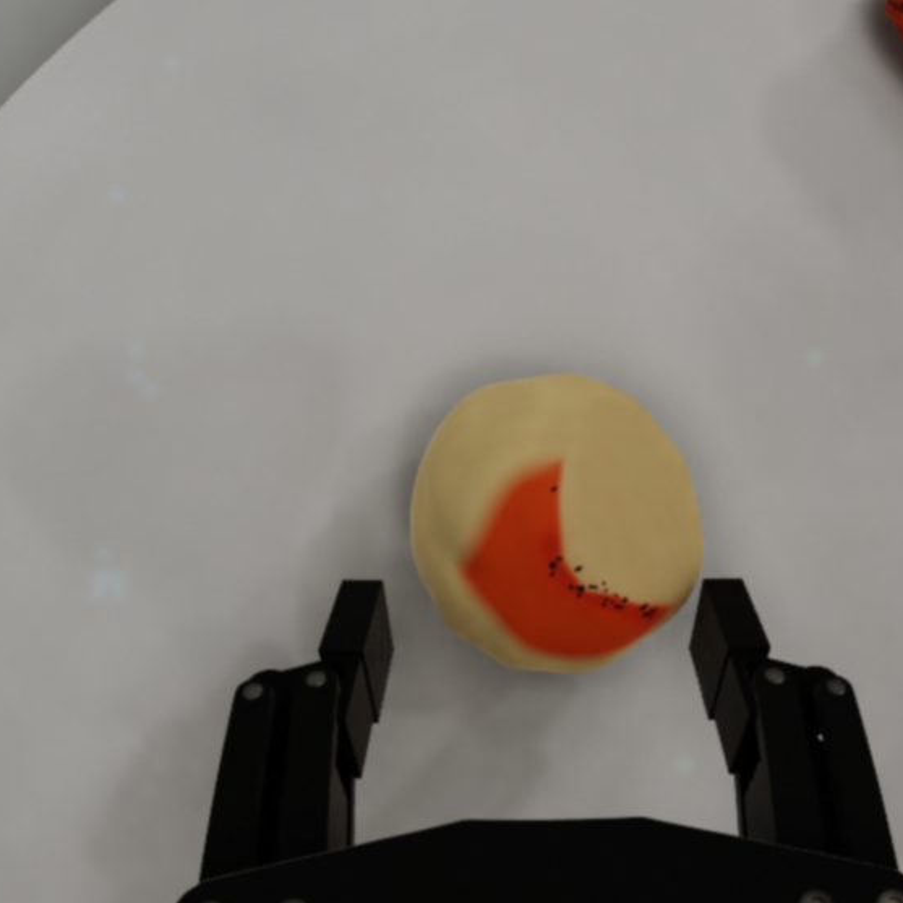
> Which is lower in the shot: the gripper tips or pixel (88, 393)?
The gripper tips
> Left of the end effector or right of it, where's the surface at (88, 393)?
Left
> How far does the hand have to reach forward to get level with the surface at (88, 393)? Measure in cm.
5.9 centimetres
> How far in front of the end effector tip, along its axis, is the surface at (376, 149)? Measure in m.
0.091 metres
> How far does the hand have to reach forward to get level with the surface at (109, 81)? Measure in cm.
11.3 centimetres
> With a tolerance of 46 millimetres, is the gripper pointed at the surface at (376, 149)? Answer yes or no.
No
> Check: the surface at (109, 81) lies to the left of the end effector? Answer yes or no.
Yes
